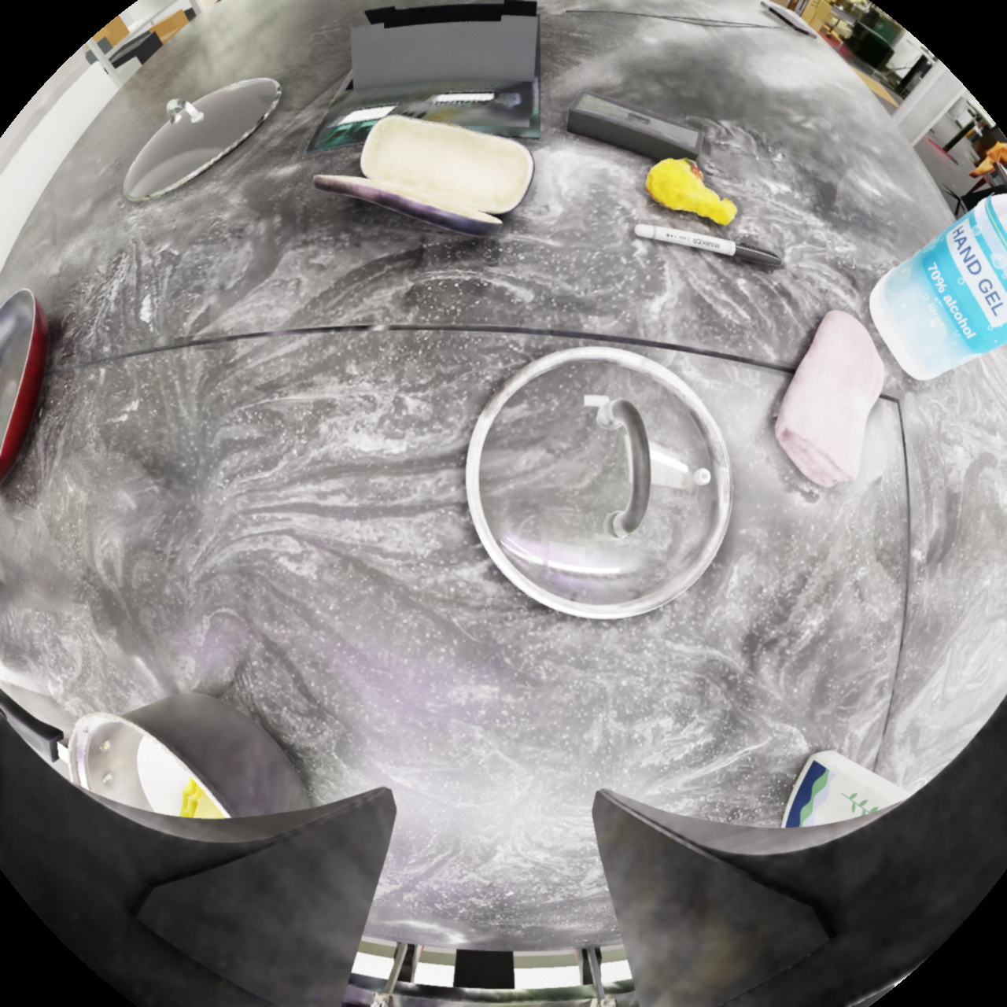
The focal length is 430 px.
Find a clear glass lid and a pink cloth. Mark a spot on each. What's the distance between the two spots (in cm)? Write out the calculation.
Clear glass lid: pixel (605, 538), depth ≈ 23.0 cm
Pink cloth: pixel (828, 408), depth ≈ 23.7 cm
Gap across the image ≈ 19.3 cm
Depth gap = 23.7 − 23.0 = 0.7 cm
Distance = √(gap across the image² + depth gap²) = √(19.3² + 0.7²) = 19.3 cm
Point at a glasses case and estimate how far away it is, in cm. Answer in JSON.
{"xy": [430, 176], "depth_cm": 27.5}
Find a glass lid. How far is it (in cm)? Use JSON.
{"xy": [212, 138], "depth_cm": 27.1}
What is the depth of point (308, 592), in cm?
25.3
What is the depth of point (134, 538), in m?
0.254
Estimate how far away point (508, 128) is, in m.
0.289
